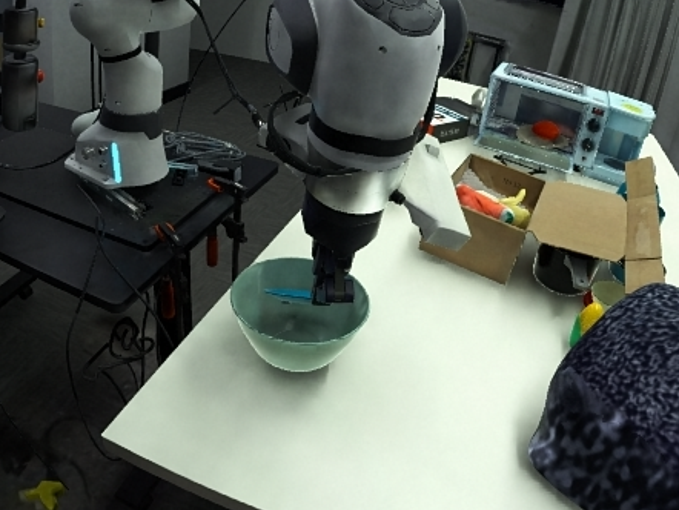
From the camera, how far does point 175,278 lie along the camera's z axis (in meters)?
0.95

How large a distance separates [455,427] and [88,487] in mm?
1076

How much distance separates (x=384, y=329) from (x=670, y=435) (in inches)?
16.04

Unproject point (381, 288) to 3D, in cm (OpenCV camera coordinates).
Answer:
(6.4, 5.0, 84.6)

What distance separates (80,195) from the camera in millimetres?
1025

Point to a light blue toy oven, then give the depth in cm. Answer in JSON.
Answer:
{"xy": [618, 126], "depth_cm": 125.6}

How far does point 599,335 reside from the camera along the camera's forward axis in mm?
571

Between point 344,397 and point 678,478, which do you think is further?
point 344,397

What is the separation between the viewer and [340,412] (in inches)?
24.78

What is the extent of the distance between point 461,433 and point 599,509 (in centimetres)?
18.4

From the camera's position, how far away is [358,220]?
1.547 feet

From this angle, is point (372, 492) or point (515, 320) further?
point (515, 320)

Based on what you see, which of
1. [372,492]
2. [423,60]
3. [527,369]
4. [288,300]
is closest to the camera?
[423,60]

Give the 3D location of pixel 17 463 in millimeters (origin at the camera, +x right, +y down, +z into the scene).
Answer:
(-859, 570, 1259)

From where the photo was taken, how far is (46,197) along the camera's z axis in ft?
3.29

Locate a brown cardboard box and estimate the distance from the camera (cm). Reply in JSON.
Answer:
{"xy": [602, 232], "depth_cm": 83.2}

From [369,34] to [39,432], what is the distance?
148.0 centimetres

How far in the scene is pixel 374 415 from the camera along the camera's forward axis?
24.85 inches

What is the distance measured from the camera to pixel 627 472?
0.47 metres
